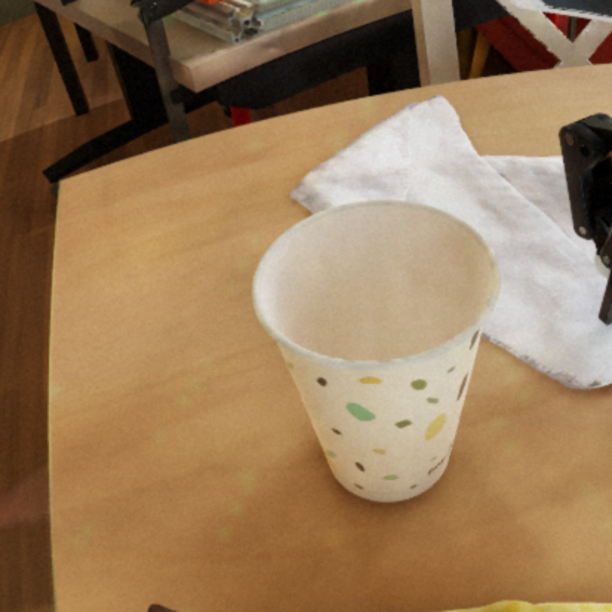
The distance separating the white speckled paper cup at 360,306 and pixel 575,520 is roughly thirteen centimetres.
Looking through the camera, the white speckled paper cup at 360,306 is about thirty-one centimetres away.
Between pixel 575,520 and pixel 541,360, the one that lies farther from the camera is pixel 541,360.
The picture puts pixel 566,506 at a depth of twenty-nine centimetres.
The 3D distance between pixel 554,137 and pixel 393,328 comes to twenty-seven centimetres.
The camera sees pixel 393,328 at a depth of thirty-two centimetres.
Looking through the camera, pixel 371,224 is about twenty-nine centimetres away.
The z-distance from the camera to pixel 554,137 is fifty centimetres.
